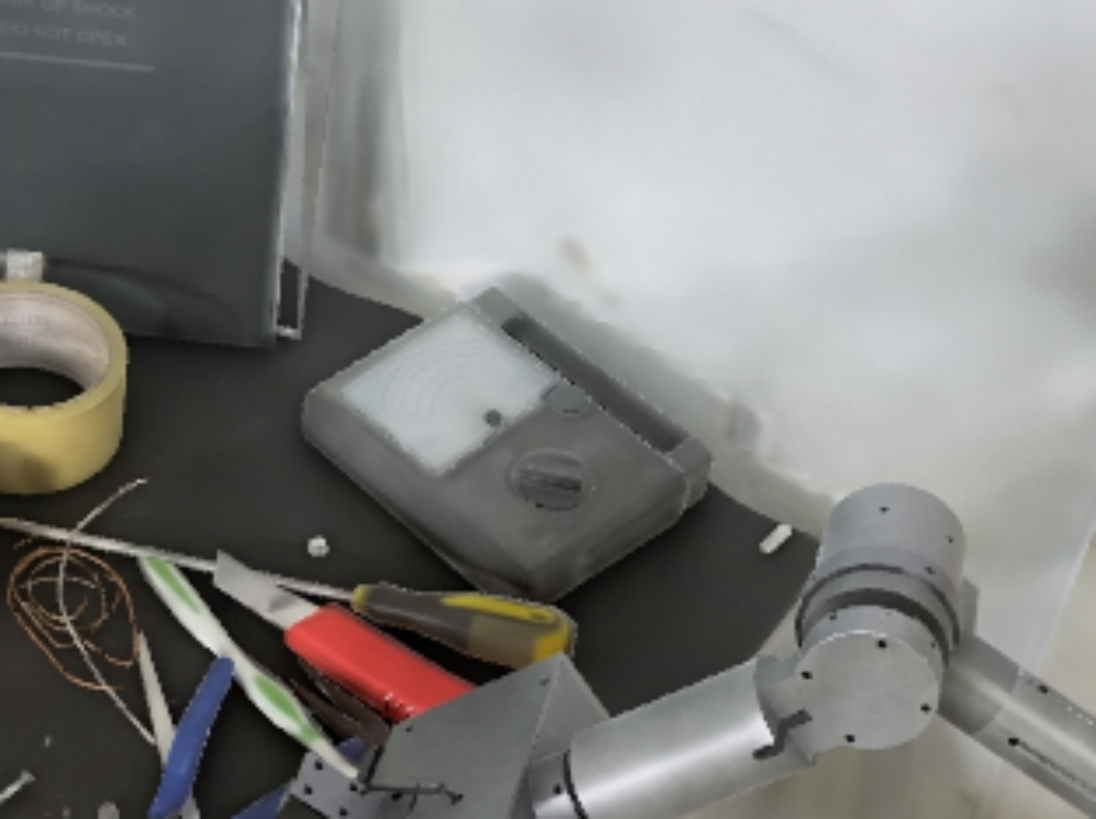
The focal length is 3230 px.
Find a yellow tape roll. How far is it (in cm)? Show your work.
Location: (61, 348)
Edges: (24, 280), (24, 492)
Span in the image = 492 - 280 = 212 px
True span ≈ 10.8 cm
Distance from the camera = focal length · true span / span in the image = 3230 · 10.8 / 212 = 164.5 cm
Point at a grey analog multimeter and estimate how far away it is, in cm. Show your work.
Location: (579, 467)
Edges: (392, 342), (629, 550)
Span in the image = √((629 - 392)² + (550 - 342)²) = 315 px
True span ≈ 16.2 cm
Distance from the camera = focal length · true span / span in the image = 3230 · 16.2 / 315 = 166.1 cm
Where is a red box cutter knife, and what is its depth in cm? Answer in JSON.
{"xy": [313, 635], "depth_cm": 150.8}
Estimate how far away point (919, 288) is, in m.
1.542
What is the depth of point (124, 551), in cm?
153.6
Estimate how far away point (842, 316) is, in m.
1.579
